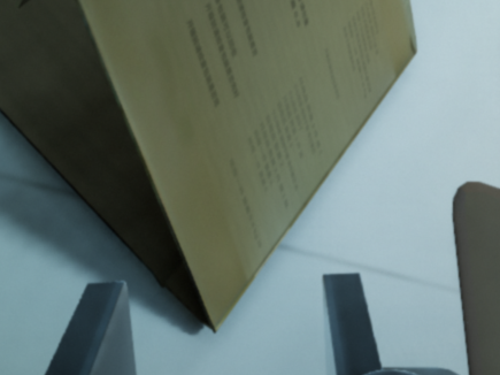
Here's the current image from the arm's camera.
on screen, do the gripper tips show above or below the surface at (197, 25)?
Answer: Below.
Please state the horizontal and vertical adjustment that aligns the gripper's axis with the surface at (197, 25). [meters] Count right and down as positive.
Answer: (-0.026, -0.014)
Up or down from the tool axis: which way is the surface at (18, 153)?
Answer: down
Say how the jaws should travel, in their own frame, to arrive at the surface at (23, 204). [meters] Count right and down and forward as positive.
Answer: (-0.104, 0.063, 0.228)
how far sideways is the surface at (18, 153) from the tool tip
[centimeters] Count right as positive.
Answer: -10.8
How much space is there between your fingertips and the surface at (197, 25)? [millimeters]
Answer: 249
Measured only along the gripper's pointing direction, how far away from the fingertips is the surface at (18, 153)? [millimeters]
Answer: 241
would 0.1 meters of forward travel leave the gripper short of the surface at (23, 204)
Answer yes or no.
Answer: Yes.
